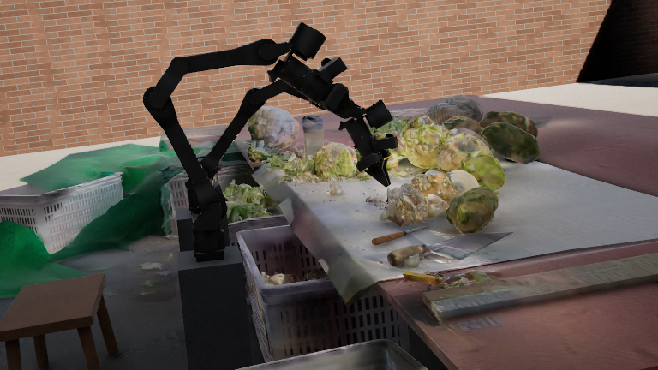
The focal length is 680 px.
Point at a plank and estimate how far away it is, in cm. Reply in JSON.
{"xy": [455, 301], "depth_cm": 112.7}
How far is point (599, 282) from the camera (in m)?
1.14
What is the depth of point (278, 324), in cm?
155.0
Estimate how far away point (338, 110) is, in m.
1.47
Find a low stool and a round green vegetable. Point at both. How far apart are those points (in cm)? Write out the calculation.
Low stool: at (46, 304), depth: about 169.8 cm
Round green vegetable: at (480, 200), depth: about 156.8 cm
Gap in the image plane: about 109.2 cm
Depth gap = 169.8 - 156.8 = 13.0 cm
Straight-line distance = sqrt(gap in the image plane^2 + depth gap^2) = sqrt(109.2^2 + 13.0^2) = 110.0 cm
